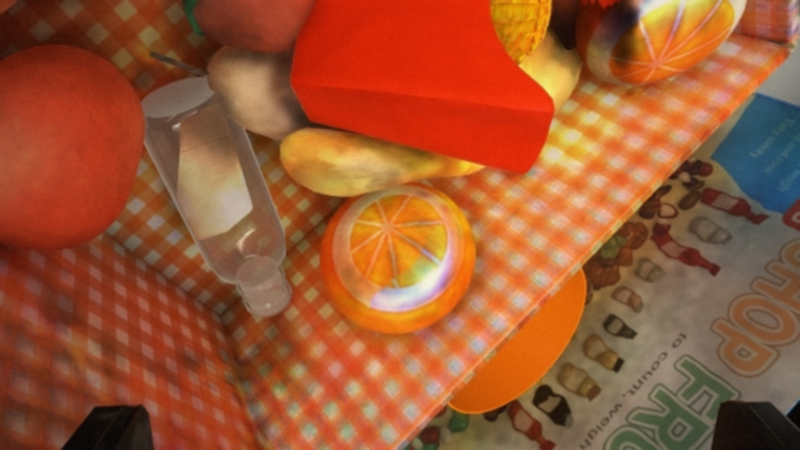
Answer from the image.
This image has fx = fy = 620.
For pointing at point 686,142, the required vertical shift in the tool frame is up.
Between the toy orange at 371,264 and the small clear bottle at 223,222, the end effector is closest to the toy orange.
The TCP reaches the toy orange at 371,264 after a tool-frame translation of 0.5 in to the left, 0.6 in down and 3.9 in forward.
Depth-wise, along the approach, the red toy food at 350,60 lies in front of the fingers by 3.1 in.
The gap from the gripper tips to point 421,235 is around 4.1 in.
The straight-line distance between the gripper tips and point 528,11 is 4.6 in.
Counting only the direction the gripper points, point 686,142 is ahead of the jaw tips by 5.2 in.
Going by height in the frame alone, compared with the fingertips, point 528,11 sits higher.
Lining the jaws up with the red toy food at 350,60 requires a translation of 0.7 in to the left and 2.0 in up.
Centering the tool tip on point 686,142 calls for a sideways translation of 3.9 in to the right.
